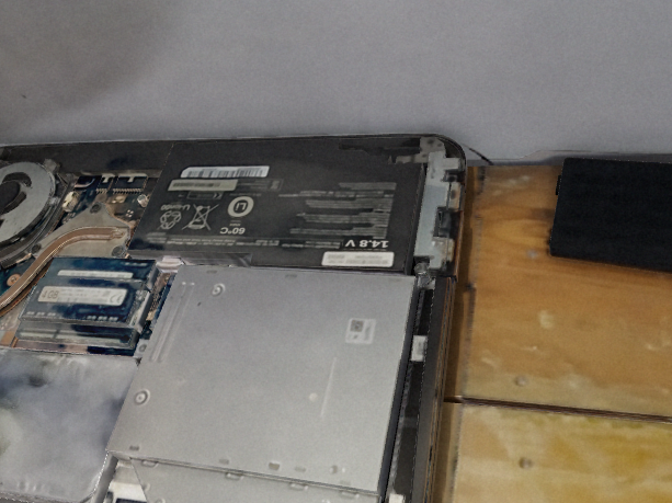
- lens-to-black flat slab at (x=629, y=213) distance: 0.329 m
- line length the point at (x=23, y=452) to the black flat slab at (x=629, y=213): 0.311 m
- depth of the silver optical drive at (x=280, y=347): 0.317 m
